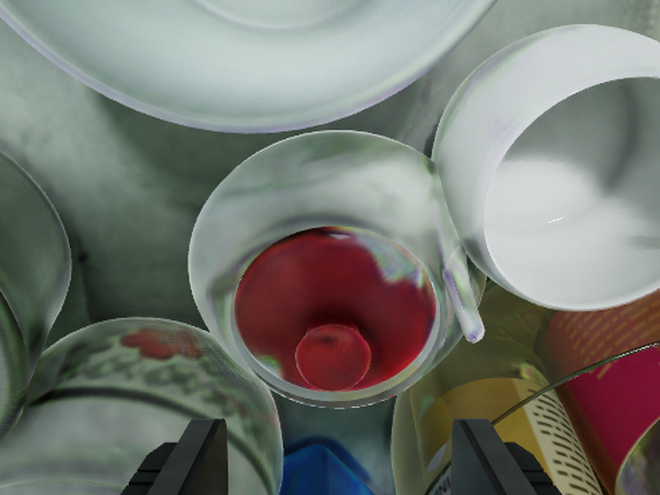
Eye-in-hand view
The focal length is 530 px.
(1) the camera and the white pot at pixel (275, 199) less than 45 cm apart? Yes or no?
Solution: Yes.
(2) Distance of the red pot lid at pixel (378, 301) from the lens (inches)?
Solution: About 7.4 in.
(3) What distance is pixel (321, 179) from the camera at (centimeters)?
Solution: About 19.7 cm.
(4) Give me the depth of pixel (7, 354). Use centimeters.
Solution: About 20.3 cm.
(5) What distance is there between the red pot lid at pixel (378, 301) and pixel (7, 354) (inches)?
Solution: About 5.6 in.
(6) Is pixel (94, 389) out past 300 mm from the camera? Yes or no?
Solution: No.
